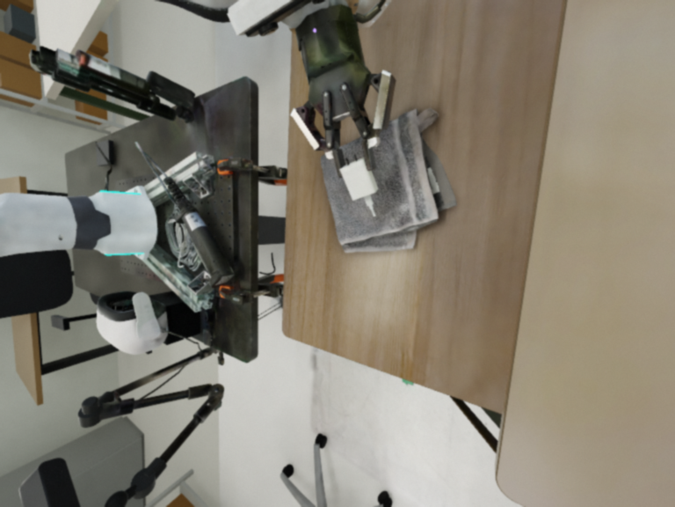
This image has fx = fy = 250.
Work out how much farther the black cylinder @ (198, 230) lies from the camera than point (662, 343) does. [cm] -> 33.7
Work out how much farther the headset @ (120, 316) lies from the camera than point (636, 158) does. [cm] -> 30.5
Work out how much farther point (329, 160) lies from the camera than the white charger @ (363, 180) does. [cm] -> 8.9
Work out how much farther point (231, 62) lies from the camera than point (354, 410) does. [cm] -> 29.5
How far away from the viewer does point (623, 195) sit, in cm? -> 18.6
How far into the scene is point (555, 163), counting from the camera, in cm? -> 20.4
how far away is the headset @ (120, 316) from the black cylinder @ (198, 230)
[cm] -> 21.8
